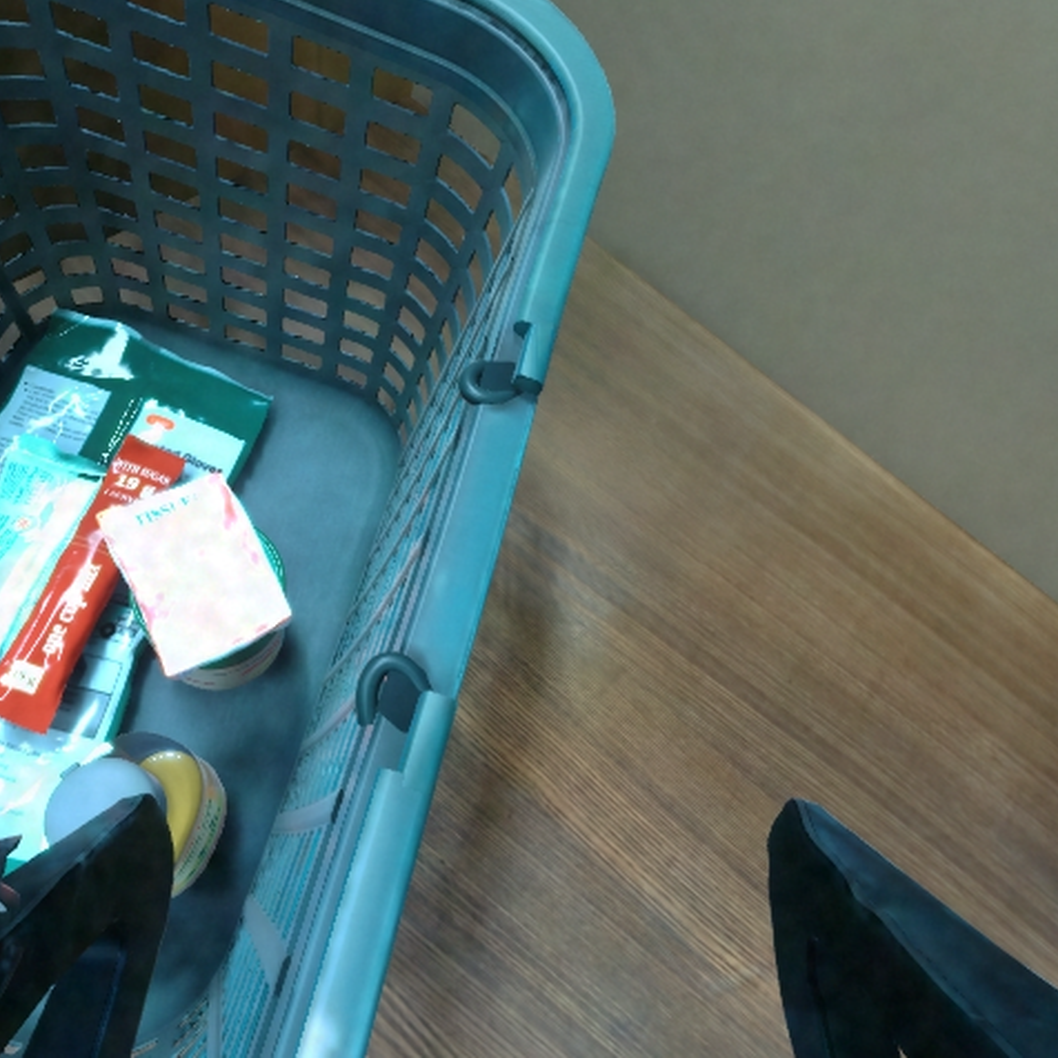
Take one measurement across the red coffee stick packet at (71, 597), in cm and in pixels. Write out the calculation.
True span ≈ 15.3 cm
Opposite edges: (7, 722), (151, 444)
Span in the image = sqrt((151 - 7)^2 + (722 - 444)^2) = 313 px
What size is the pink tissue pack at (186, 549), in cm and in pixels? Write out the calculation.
True span ≈ 7.5 cm
Opposite edges: (160, 493), (234, 653)
Span in the image = sqrt((234 - 160)^2 + (653 - 493)^2) = 176 px
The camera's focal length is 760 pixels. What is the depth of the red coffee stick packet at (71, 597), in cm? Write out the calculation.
Distance = focal length * true span / span in the image = 760 * 15.3 / 313 = 37.2 cm
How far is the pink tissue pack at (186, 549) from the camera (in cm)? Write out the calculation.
Distance = focal length * true span / span in the image = 760 * 7.5 / 176 = 32.4 cm
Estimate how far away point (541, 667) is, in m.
0.47
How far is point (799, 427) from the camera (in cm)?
59.5
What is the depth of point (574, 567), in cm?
50.4
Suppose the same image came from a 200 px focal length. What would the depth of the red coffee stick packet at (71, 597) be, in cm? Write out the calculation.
Distance = focal length * true span / span in the image = 200 * 15.3 / 313 = 9.8 cm
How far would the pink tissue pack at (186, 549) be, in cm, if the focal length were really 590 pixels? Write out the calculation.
Distance = focal length * true span / span in the image = 590 * 7.5 / 176 = 25.1 cm
